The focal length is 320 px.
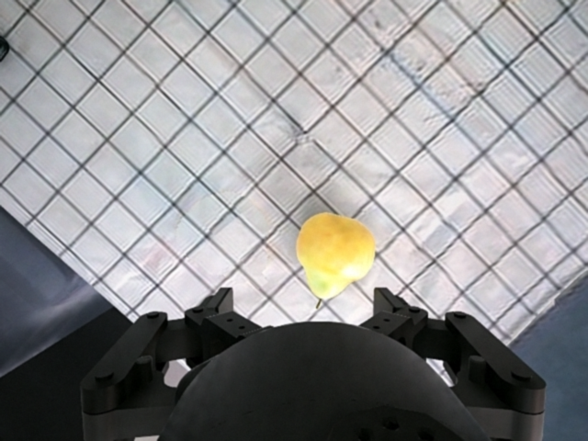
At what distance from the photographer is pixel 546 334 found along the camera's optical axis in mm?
353

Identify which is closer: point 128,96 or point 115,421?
point 115,421

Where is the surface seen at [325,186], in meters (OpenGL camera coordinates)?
(0.033, 0.035, -0.339)

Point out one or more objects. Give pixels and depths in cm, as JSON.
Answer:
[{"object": "yellow fruit", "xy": [343, 244], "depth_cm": 27.2}]

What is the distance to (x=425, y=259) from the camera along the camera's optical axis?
34.6cm

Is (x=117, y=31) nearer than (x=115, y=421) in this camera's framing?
No

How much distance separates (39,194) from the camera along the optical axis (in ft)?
1.113

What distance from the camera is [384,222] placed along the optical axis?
342 mm

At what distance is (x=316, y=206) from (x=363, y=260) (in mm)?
88

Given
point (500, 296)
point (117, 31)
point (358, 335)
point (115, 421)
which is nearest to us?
point (358, 335)

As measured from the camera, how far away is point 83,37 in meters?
0.326

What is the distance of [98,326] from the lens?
0.595 m

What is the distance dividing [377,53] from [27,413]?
59.3 cm

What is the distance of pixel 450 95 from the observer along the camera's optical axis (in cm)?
33.1

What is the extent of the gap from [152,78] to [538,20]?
39.7 centimetres

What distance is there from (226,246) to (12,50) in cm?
29.4

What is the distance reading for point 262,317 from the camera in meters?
0.351

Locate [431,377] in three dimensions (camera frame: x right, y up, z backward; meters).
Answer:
(0.027, -0.031, -0.064)
